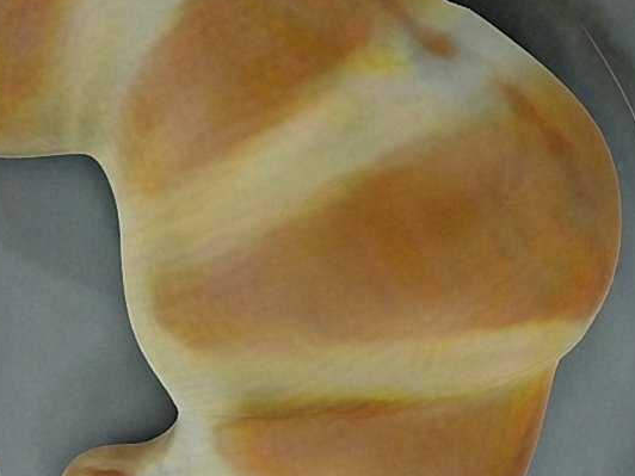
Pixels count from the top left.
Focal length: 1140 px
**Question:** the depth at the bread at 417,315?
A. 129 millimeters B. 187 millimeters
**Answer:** A.

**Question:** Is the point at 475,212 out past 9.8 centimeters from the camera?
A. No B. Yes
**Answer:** B.

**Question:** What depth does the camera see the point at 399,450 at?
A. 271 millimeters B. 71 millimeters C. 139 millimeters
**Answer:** C.

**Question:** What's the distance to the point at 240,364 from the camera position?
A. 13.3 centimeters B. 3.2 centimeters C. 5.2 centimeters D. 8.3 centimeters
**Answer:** A.

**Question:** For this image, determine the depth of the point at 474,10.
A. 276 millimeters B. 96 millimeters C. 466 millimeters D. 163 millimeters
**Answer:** D.

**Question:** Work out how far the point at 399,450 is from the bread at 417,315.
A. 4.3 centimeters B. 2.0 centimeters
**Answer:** B.

